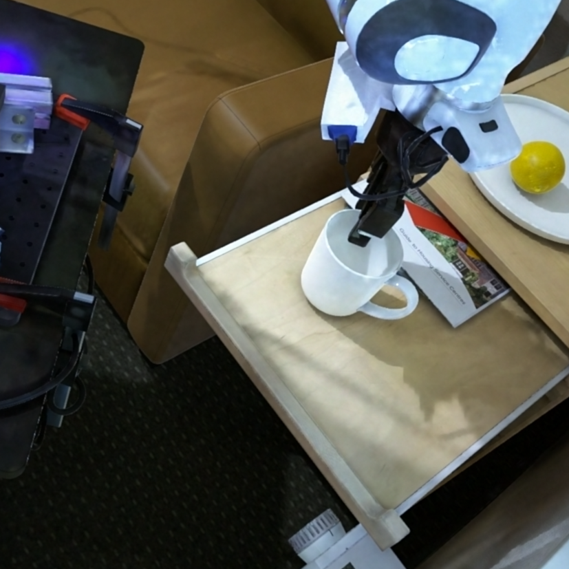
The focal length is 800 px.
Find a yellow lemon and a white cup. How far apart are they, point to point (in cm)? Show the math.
Yellow lemon: pixel (535, 163), depth ≈ 103.0 cm
White cup: pixel (335, 272), depth ≈ 84.9 cm
Offset across the image ≈ 31.3 cm
Depth offset = 103.0 - 84.9 = 18.1 cm
Distance = √(offset across the image² + depth offset²) = √(31.3² + 18.1²) = 36.2 cm
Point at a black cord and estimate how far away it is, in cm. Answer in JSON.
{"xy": [8, 403], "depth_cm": 69.8}
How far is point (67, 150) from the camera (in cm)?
88.0
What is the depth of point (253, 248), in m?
0.947
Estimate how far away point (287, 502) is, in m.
1.508
